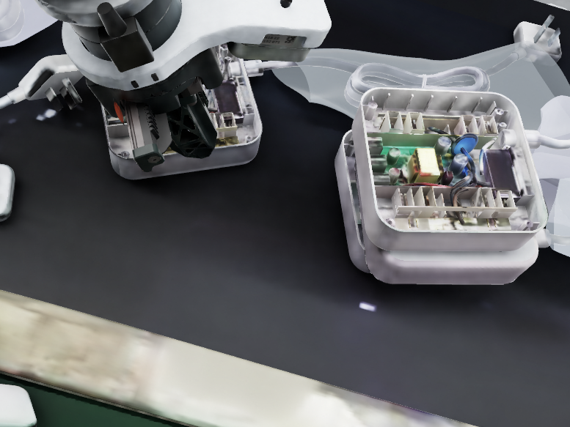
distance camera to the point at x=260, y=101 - 18 inches
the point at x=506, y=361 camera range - 16 inches
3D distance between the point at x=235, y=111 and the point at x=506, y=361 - 10 inches
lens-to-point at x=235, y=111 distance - 17 inches
